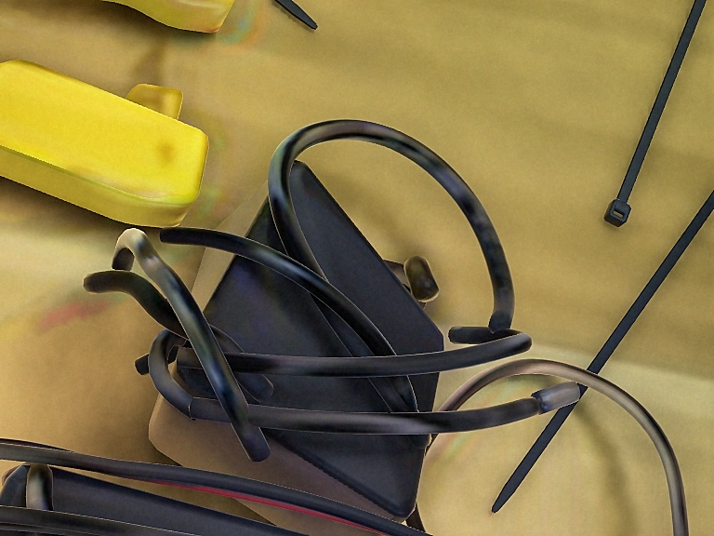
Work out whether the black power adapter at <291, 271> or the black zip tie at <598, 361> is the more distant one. black zip tie
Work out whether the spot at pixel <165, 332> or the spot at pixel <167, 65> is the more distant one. spot at pixel <167, 65>
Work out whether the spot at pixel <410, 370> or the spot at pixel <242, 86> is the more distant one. spot at pixel <242, 86>
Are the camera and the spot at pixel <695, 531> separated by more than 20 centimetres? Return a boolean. true
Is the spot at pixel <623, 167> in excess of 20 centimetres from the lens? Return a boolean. true
